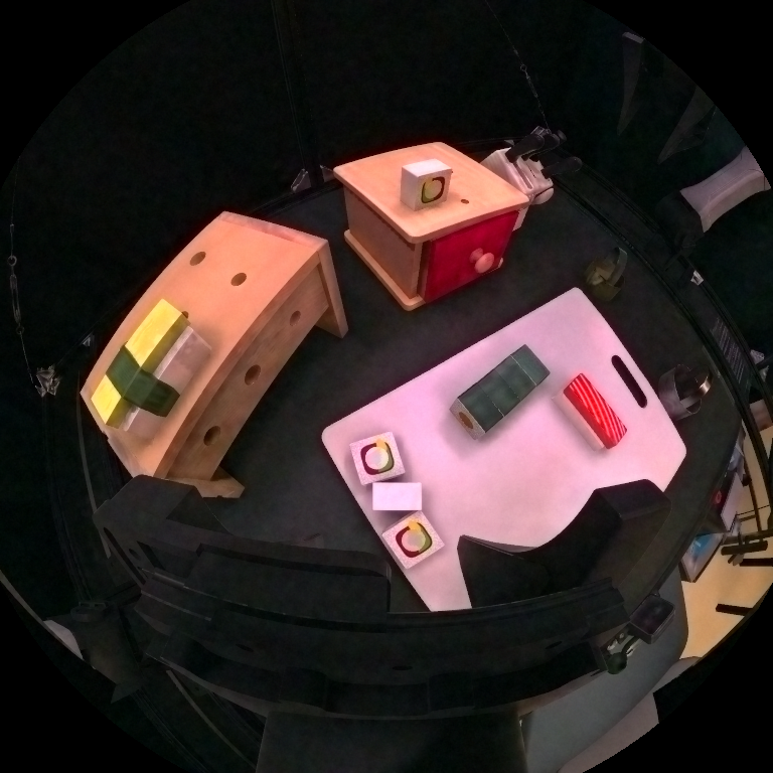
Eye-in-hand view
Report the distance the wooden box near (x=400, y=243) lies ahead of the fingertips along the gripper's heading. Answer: The fingertips would draw level with the wooden box near (x=400, y=243) after a forward move of 17.5cm.
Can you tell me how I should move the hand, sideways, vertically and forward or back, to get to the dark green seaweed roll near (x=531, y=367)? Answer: Relative to the gripper's fingertips, the dark green seaweed roll near (x=531, y=367) is positioned 12.4cm right, 6.0cm up and 12.8cm forward.
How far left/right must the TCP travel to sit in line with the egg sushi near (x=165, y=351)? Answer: The side-to-side move that centers the gripper on the egg sushi near (x=165, y=351) is 12.6cm left.
